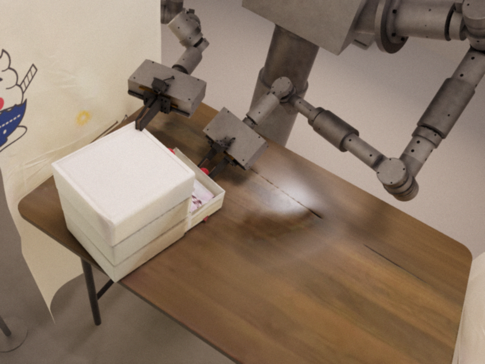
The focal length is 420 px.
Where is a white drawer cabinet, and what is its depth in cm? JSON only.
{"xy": [143, 188], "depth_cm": 75.7}
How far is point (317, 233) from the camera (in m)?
1.049
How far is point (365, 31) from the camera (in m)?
1.016
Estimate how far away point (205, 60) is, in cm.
268.8
